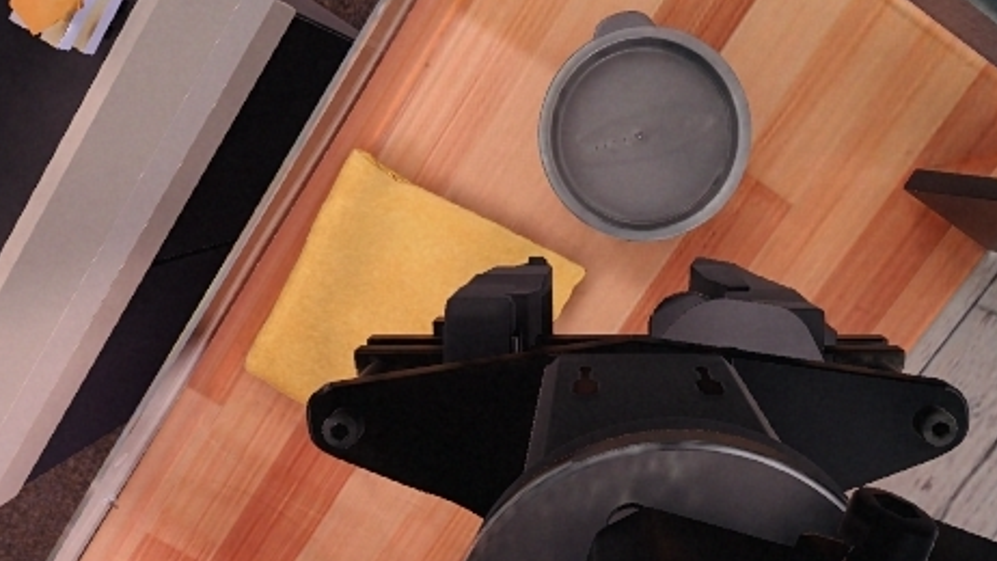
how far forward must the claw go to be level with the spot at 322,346 85 mm.
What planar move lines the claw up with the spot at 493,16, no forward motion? Left by 45 mm, then up by 88 mm.
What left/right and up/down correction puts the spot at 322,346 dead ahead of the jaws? Left by 112 mm, then down by 38 mm.
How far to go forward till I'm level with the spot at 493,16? 99 mm.
